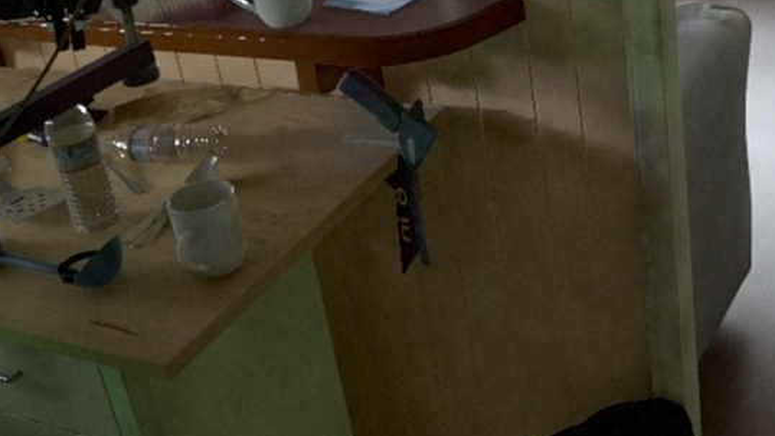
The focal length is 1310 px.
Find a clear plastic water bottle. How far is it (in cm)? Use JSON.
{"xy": [69, 143], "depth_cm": 167.8}
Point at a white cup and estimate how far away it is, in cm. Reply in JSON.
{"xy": [221, 245], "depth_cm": 156.7}
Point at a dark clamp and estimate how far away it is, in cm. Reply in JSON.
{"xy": [408, 120], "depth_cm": 177.2}
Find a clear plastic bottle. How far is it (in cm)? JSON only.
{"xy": [206, 137], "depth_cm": 185.0}
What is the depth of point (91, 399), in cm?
163.1
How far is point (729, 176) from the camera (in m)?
2.596
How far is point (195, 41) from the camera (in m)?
1.919
